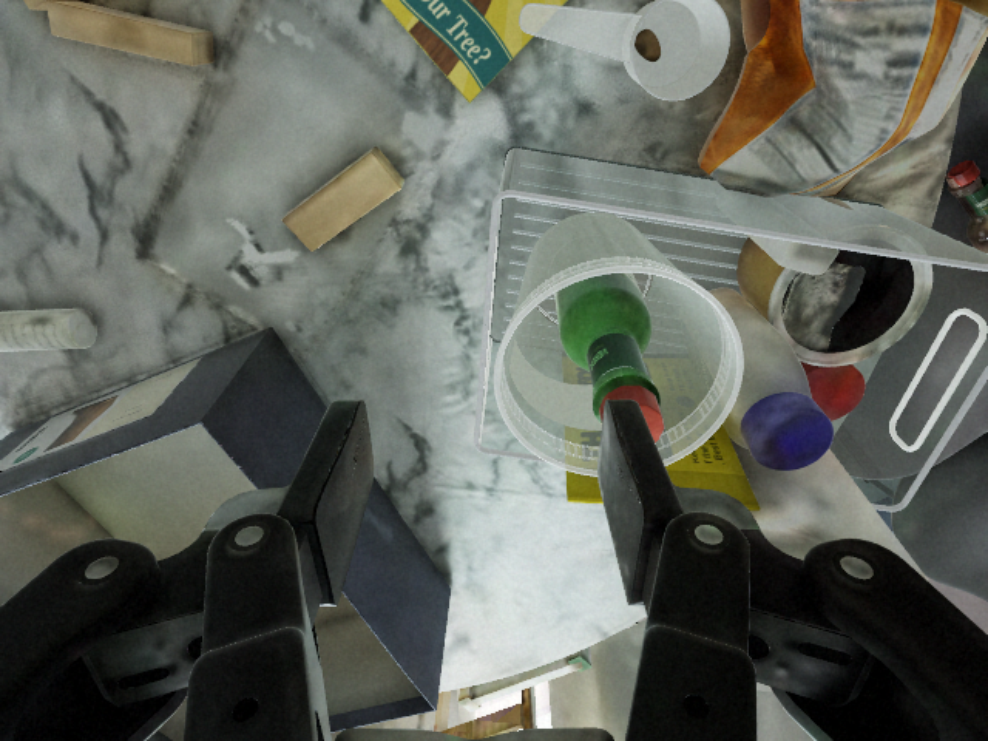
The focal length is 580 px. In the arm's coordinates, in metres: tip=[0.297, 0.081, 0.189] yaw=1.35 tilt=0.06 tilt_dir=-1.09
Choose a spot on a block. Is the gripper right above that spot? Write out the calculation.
Block: pixel (173, 40)
Where the gripper would land: (510, 172)
Offset right in the picture ~ -0.180 m
Offset up in the picture ~ 0.070 m
Picture right, in the arm's axes = (cos(yaw), sin(yaw)) = (cos(1.35), sin(1.35)) = (0.219, 0.976)
Picture up, in the arm's axes = (-sin(yaw), cos(yaw)) = (-0.976, 0.219)
Move = offset right * picture right + offset up * picture up = -0.180 * (0.219, 0.976) + 0.070 * (-0.976, 0.219) = (-0.108, -0.160) m
Target = tip + move = (0.297, 0.081) + (-0.108, -0.160) = (0.189, -0.079) m
Length of the move = sqrt((-0.108)**2 + (-0.160)**2) = 0.193 m
Lined up (within 0.02 m)? 0.193 >= 0.02, so no
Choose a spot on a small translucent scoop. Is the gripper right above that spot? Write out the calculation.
Small translucent scoop: pixel (689, 73)
Where the gripper would land: (510, 172)
Offset right in the picture ~ 0.098 m
Offset up in the picture ~ 0.055 m
Picture right, in the arm's axes = (cos(yaw), sin(yaw)) = (cos(1.35), sin(1.35)) = (0.219, 0.976)
Picture up, in the arm's axes = (-sin(yaw), cos(yaw)) = (-0.976, 0.219)
Move = offset right * picture right + offset up * picture up = 0.098 * (0.219, 0.976) + 0.055 * (-0.976, 0.219) = (-0.032, 0.108) m
Target = tip + move = (0.297, 0.081) + (-0.032, 0.108) = (0.265, 0.189) m
Length of the move = sqrt((-0.032)**2 + 0.108**2) = 0.113 m
Lined up (within 0.02 m)? 0.113 >= 0.02, so no
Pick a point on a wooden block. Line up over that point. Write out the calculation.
Wooden block: pixel (363, 178)
Where the gripper would land: (510, 172)
Offset right in the picture ~ -0.088 m
Offset up in the picture ~ -0.001 m
Picture right, in the arm's axes = (cos(yaw), sin(yaw)) = (cos(1.35), sin(1.35)) = (0.219, 0.976)
Picture up, in the arm's axes = (-sin(yaw), cos(yaw)) = (-0.976, 0.219)
Move = offset right * picture right + offset up * picture up = -0.088 * (0.219, 0.976) + (-0.001) * (-0.976, 0.219) = (-0.018, -0.086) m
Target = tip + move = (0.297, 0.081) + (-0.018, -0.086) = (0.279, -0.005) m
Length of the move = sqrt((-0.018)**2 + (-0.086)**2) = 0.088 m
Already lined up (within 0.02 m)? 0.088 >= 0.02, so no
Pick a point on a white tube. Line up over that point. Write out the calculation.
White tube: pixel (54, 326)
Where the gripper would land: (510, 172)
Offset right in the picture ~ -0.312 m
Offset up in the picture ~ -0.101 m
Picture right, in the arm's axes = (cos(yaw), sin(yaw)) = (cos(1.35), sin(1.35)) = (0.219, 0.976)
Picture up, in the arm's axes = (-sin(yaw), cos(yaw)) = (-0.976, 0.219)
Move = offset right * picture right + offset up * picture up = -0.312 * (0.219, 0.976) + (-0.101) * (-0.976, 0.219) = (0.030, -0.327) m
Target = tip + move = (0.297, 0.081) + (0.030, -0.327) = (0.327, -0.246) m
Length of the move = sqrt(0.030**2 + (-0.327)**2) = 0.328 m
Already lined up (within 0.02 m)? 0.328 >= 0.02, so no
